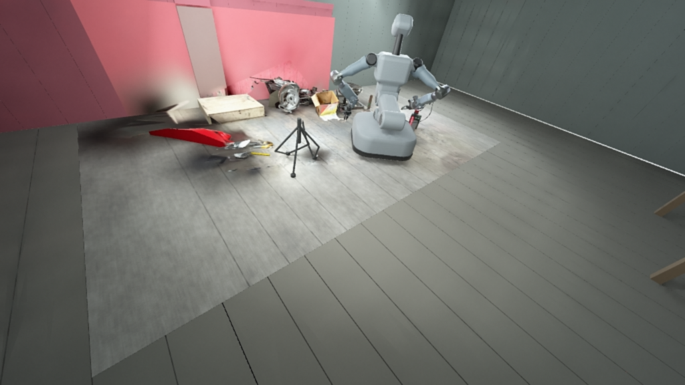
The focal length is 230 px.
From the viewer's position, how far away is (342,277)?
4.114 ft

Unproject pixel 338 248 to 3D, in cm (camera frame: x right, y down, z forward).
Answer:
(-2.2, 34.2, 138.7)

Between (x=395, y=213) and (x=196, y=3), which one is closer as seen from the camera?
(x=395, y=213)

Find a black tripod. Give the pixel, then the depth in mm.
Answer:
[299,134], 1796 mm

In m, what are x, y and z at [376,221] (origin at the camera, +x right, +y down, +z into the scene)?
(0.235, 0.203, 1.598)

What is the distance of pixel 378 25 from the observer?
3.395m

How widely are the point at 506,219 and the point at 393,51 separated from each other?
1.693 m

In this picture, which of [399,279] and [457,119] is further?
[457,119]

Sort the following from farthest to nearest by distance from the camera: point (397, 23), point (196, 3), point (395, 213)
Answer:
point (196, 3) > point (397, 23) > point (395, 213)

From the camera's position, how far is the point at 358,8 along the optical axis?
3.039m

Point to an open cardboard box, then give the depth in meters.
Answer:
(331, 101), 2.876 meters

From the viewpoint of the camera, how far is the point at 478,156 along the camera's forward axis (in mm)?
2546

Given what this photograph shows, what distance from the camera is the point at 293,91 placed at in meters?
2.570

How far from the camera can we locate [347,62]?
3425mm

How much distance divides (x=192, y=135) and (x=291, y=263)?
1500 millimetres

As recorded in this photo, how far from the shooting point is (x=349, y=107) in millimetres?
2499

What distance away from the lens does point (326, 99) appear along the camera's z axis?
9.316 feet

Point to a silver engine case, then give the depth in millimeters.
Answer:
[291,96], 2569 millimeters

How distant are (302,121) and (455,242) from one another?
4.887 feet

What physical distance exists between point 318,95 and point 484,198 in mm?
2065
